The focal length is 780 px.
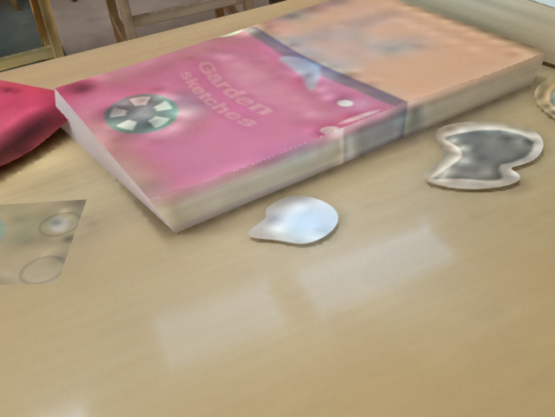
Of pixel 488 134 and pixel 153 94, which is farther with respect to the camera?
pixel 153 94

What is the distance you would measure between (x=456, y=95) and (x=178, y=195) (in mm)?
159

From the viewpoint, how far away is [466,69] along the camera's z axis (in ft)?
1.366

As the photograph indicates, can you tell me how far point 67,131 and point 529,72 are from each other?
260 mm

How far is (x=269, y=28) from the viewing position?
0.497m

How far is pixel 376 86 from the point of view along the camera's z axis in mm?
409

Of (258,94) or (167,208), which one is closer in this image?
(167,208)

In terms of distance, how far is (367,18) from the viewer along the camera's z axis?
493 millimetres

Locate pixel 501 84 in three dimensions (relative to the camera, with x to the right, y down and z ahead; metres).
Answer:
(0.121, -0.067, 0.419)

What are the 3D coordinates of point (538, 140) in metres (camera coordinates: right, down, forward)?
(0.127, -0.033, 0.377)

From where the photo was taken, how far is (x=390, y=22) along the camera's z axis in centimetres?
48.5

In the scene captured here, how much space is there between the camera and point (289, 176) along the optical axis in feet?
1.212

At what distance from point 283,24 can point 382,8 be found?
6.6 cm

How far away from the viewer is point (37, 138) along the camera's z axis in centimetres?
43.1

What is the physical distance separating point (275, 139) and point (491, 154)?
0.103 meters

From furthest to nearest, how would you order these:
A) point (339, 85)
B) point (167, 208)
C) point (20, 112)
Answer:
point (20, 112)
point (339, 85)
point (167, 208)

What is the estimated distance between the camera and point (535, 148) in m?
0.370
